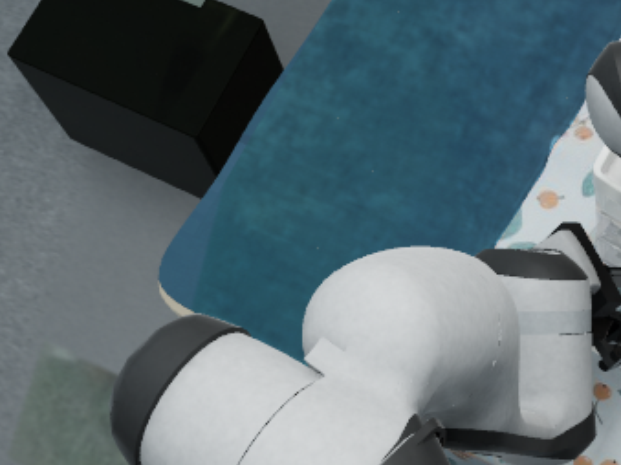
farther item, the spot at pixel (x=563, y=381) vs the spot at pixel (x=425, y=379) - The spot at pixel (x=563, y=381)
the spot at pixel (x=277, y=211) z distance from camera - 1.63 metres
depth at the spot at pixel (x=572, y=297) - 1.08 metres
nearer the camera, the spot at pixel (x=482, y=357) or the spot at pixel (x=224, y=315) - The spot at pixel (x=482, y=357)
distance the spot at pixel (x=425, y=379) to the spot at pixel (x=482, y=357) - 0.06 metres
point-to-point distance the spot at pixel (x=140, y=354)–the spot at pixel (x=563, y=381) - 0.42 metres
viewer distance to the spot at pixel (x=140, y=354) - 0.79 metres
